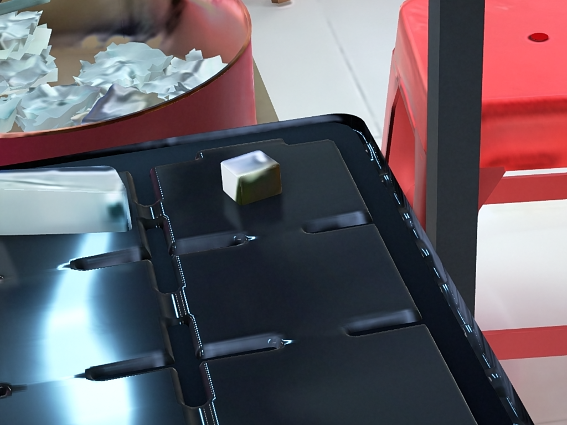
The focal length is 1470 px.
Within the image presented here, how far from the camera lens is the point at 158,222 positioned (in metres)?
0.674

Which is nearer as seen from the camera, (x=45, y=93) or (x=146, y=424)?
(x=146, y=424)

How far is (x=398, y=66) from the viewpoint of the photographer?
5.854 feet

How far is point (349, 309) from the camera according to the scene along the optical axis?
60.1 cm

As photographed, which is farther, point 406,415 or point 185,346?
point 185,346

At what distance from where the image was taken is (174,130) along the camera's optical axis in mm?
908

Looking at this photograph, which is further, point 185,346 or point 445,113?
point 445,113

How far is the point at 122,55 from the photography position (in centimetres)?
108.9

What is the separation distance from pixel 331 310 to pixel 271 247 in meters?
0.057

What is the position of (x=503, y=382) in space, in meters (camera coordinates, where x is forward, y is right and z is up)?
(0.560, 0.084, -0.065)

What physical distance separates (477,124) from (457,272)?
0.551 ft

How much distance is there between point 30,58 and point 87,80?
0.051m

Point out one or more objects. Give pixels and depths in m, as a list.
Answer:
- small white block [250, 176]: 0.671 m
- white tapered block [82, 198]: 0.656 m

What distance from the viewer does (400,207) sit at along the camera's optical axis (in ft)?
2.244

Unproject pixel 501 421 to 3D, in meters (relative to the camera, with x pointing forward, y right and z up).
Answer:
(0.537, 0.080, -0.077)

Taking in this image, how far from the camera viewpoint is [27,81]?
3.458 feet

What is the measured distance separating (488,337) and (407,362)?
1133 millimetres

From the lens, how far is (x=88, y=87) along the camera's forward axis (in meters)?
1.039
